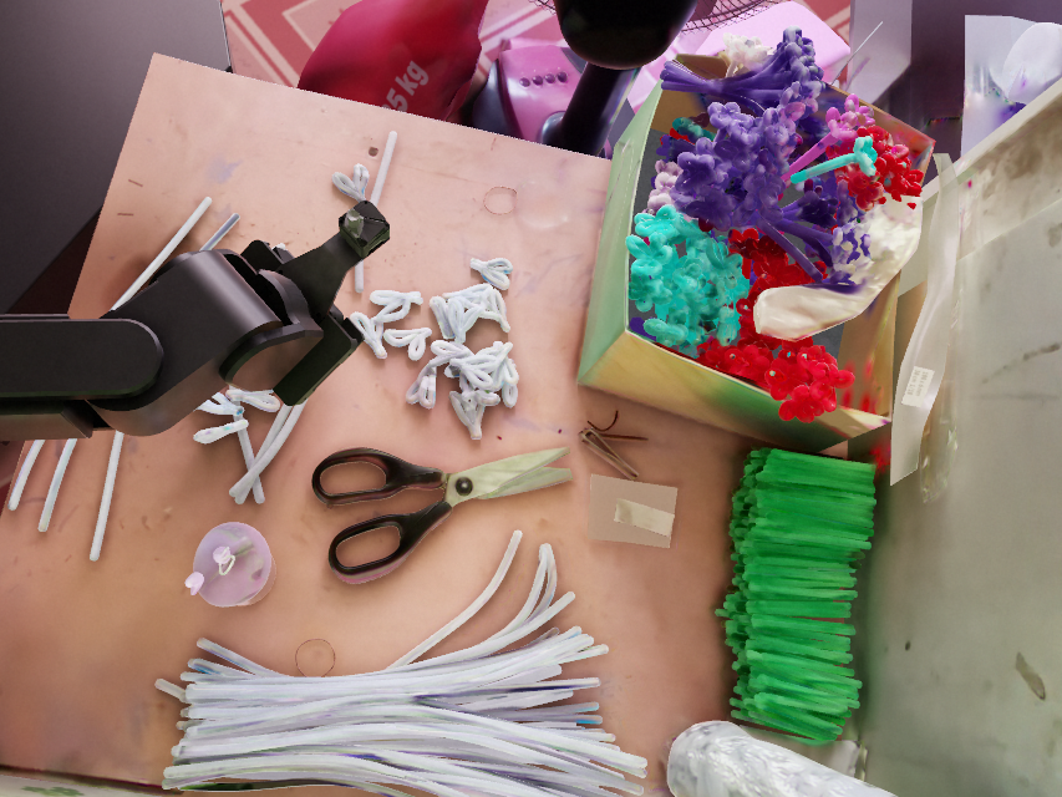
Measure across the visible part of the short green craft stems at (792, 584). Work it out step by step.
Actual size ≈ 22.1 cm
Endpoints: (782, 729), (803, 450)
Size in the image = √((803 − 782)² + (729 − 450)²) = 280 px
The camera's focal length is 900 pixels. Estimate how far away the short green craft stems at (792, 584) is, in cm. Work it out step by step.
Distance = focal length × actual size ÷ size in the image = 900 × 22.1 ÷ 280 = 71.0 cm
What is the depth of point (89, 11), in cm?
101.3
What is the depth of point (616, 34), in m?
0.874
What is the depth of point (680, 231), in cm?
65.7
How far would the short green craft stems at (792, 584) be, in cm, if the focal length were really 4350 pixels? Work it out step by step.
Distance = focal length × actual size ÷ size in the image = 4350 × 22.1 ÷ 280 = 343.3 cm
